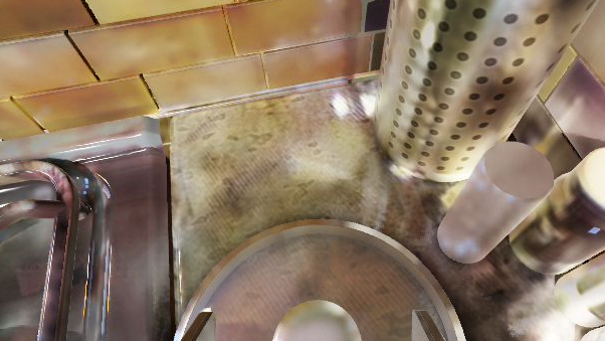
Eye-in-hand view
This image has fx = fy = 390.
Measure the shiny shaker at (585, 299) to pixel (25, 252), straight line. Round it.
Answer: about 0.39 m
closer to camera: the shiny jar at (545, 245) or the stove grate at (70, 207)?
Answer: the shiny jar
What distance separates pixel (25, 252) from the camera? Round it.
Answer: about 0.31 m
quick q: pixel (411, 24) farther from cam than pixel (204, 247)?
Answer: no
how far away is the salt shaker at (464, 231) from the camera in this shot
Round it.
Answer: about 0.24 m
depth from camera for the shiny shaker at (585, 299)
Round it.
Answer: about 0.23 m
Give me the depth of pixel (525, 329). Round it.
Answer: about 0.25 m
